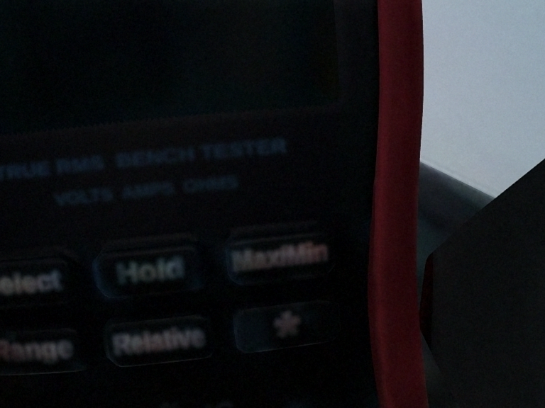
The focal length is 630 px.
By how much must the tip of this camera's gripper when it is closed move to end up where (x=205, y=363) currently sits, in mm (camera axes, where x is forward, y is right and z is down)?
(-5, 6, 10)

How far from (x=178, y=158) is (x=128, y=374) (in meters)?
0.031

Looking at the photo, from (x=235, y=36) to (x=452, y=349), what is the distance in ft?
0.164

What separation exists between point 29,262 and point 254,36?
0.142ft

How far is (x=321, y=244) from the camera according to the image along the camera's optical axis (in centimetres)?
8.7

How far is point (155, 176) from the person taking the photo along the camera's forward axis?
8.5 centimetres

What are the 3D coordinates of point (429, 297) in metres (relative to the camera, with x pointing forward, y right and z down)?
(0.092, 0.022, 0.013)

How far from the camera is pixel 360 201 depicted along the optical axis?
0.089m

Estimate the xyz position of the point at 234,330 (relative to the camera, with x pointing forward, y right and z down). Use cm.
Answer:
(8.7, -0.5, 1.7)

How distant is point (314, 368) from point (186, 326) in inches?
0.77

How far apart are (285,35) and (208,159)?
0.020m

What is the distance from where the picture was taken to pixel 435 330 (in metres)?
0.089

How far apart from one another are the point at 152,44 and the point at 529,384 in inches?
2.39

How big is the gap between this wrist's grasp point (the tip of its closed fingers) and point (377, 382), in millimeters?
34

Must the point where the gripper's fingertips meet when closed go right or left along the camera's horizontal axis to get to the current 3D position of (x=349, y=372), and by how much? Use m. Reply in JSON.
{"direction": "right", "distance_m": 0.026}

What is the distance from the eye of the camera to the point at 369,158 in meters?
0.088

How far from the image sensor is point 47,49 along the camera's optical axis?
8.4 centimetres

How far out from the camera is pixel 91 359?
87 mm

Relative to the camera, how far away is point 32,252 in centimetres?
8.6

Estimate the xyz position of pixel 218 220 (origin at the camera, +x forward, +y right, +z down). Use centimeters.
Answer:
(8.6, -0.7, 0.2)

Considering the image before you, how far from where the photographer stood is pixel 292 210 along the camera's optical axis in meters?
0.088
